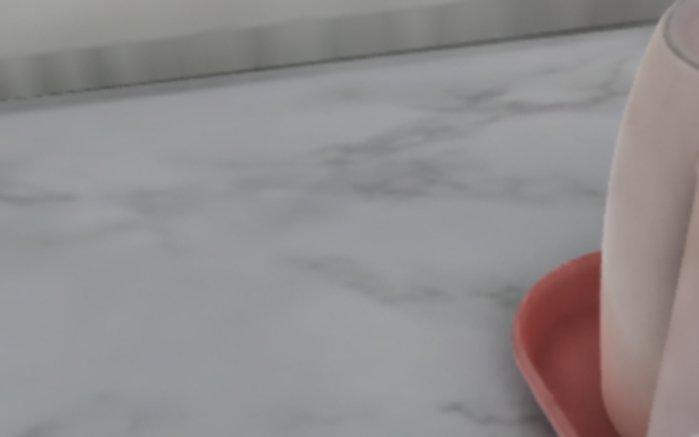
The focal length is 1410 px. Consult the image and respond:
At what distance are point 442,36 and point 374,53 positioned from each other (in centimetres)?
2.7

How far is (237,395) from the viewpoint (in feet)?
1.25

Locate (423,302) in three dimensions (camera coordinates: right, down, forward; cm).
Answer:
(2.1, 2.4, 40.2)

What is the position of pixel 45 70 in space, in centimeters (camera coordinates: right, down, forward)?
(-11.6, -5.6, 55.7)

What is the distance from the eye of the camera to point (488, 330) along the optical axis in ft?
1.28

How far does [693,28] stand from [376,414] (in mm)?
132

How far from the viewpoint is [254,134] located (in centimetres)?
48.9

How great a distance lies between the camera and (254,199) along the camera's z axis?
456 millimetres

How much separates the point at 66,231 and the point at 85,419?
9.1 cm

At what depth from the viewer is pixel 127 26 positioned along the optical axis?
54.8 cm

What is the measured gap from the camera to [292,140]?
483 mm

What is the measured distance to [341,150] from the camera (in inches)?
18.64

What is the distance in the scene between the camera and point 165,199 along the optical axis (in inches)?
18.21

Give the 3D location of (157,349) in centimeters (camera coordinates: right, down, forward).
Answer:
(-5.4, 3.7, 40.1)

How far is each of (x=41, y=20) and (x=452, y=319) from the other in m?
0.23

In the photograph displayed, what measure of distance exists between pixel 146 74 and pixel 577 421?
27.1 cm

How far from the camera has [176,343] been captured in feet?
1.32
